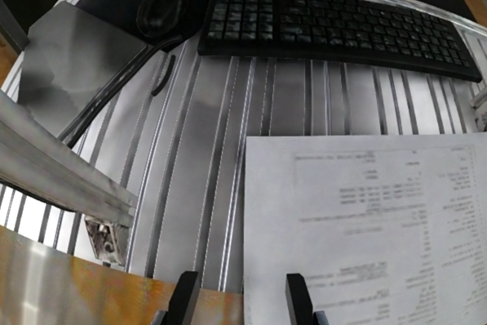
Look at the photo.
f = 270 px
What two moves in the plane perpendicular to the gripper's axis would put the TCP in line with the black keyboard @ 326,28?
You'd move 94 mm to the right and 210 mm up.
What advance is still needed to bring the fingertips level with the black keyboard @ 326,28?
Around 141 mm to go.
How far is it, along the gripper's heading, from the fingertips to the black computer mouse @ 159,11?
That'd be 132 mm.
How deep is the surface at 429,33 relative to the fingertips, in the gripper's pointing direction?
Around 151 mm to go.
